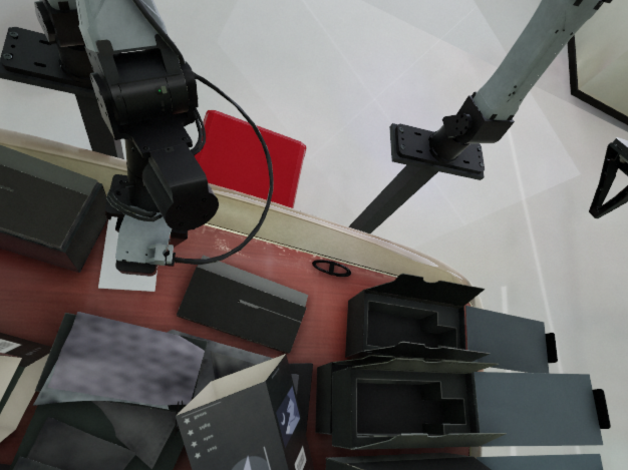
<question>The flat black box located at [237, 300] length?</question>
<answer>around 16.7 cm</answer>
<question>camera to the flat black box located at [237, 300] distance pls</question>
<answer>around 59.4 cm</answer>
<question>With the gripper opened to 5 cm, will the flat black box located at [237, 300] fit between the fingers?</question>
<answer>no</answer>
<question>What is the Euclidean distance between the printed sleeve located at [222, 433] and the flat black box located at [237, 300]?</question>
<answer>around 19.8 cm</answer>
